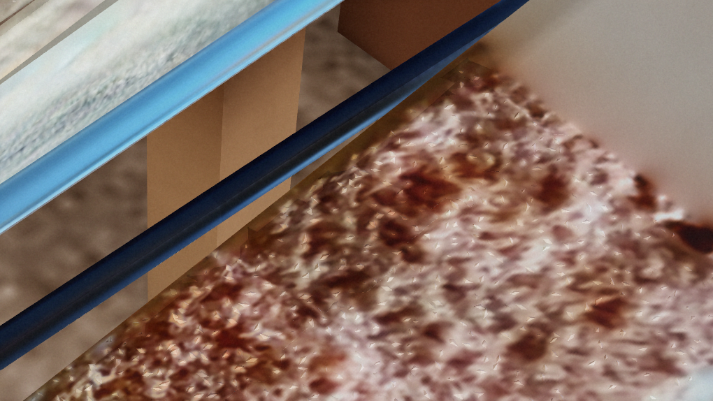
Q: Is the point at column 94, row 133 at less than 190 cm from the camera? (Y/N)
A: Y.
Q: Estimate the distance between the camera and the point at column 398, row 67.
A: Roughly 113.8 cm.
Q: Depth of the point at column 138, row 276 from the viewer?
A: Roughly 103.5 cm.
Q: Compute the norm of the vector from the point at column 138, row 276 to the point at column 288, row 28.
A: Roughly 14.4 cm.
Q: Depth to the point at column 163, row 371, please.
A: Roughly 91.4 cm.
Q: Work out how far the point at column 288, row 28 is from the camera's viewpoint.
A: Roughly 97.7 cm.
